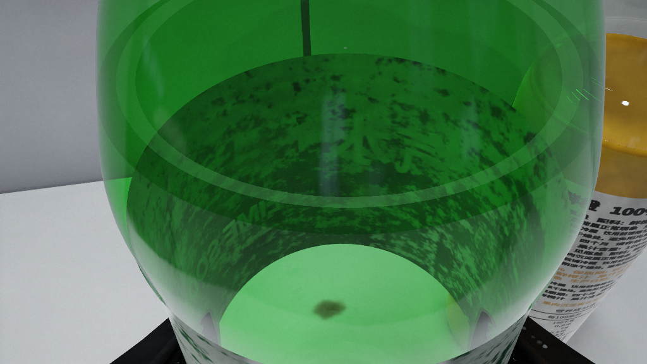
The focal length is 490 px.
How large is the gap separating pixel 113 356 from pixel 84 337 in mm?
19

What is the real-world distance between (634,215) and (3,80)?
0.270 meters

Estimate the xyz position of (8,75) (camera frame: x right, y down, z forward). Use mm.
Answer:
(-153, -52, 240)

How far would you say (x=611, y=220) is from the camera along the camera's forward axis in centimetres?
12.9

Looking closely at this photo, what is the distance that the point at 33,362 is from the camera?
22.5 cm

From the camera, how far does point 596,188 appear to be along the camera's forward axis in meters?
0.123

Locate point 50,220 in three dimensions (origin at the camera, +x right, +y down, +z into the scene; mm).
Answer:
(-154, 22, 278)

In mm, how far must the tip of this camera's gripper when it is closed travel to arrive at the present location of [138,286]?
162

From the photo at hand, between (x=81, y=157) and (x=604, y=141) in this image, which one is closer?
(x=604, y=141)

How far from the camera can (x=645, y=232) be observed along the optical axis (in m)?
0.134

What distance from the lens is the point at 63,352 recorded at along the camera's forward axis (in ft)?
0.746

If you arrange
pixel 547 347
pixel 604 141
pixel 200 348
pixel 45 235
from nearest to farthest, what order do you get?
pixel 200 348 < pixel 547 347 < pixel 604 141 < pixel 45 235

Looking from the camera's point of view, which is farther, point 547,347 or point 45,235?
point 45,235

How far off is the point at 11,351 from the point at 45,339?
1.5 centimetres

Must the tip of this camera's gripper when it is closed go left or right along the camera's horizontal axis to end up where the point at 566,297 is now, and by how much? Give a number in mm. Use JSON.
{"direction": "right", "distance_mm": 74}

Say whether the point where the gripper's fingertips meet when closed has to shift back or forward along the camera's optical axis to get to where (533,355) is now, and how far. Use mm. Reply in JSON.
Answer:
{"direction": "back", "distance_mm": 35}

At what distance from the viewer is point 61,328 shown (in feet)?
0.772

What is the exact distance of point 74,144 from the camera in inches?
10.97

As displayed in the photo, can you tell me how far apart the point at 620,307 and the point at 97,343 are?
0.811ft

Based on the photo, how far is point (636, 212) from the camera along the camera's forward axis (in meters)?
0.125

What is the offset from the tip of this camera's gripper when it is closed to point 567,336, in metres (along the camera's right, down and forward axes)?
(0.088, 0.024, 0.068)

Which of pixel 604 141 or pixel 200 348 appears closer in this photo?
pixel 200 348

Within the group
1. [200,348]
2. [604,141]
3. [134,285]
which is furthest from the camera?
[134,285]

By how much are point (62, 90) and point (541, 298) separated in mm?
239

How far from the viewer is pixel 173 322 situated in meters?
0.065

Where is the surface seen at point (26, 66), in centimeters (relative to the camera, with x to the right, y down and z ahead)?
(-14.3, -5.6, 23.8)
